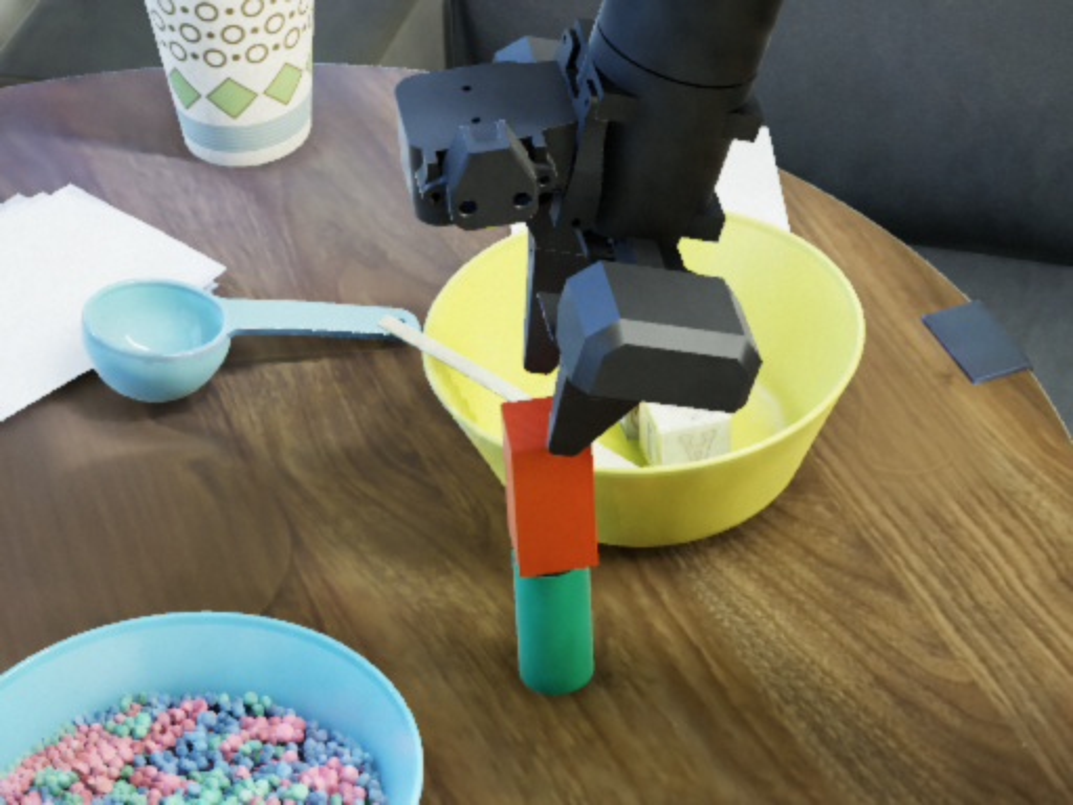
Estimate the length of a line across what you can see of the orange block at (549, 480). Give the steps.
Actual size ≈ 6.6 cm
Edge pixels: (543, 396), (556, 572)
Size in the image = √((556 - 543)² + (572 - 396)²) = 176 px
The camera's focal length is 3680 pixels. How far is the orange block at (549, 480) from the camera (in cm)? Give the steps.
Distance from the camera = focal length × actual size / size in the image = 3680 × 6.6 / 176 = 138.0 cm
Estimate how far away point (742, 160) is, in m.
1.645
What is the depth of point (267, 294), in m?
1.591
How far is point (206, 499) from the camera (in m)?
1.482
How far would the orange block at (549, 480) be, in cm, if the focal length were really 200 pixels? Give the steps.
Distance from the camera = focal length × actual size / size in the image = 200 × 6.6 / 176 = 7.5 cm
